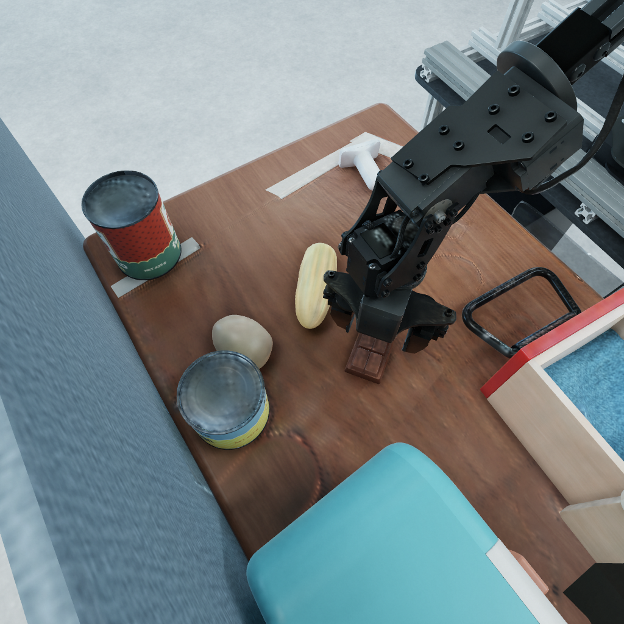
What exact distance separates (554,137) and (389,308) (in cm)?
12.8

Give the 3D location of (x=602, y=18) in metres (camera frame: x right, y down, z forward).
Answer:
(0.139, -0.140, 0.219)

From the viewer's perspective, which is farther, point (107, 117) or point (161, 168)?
point (107, 117)

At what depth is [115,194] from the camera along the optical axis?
0.402 m

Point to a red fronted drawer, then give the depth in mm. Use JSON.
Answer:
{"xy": [536, 397], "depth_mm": 331}

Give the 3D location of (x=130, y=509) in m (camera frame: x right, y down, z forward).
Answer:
(-0.058, 0.063, 0.145)

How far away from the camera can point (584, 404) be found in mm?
350

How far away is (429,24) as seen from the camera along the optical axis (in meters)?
1.807

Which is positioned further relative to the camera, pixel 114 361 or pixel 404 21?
pixel 404 21

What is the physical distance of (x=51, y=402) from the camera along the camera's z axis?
131 mm

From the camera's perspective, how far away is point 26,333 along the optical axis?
14.4cm

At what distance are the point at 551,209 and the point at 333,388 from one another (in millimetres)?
565

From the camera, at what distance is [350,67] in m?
1.675

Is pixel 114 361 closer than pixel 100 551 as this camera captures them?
No

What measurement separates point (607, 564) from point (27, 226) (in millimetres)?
433

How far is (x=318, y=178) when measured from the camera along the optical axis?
51.7 cm

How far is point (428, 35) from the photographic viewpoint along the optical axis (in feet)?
5.808

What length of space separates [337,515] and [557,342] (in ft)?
0.682
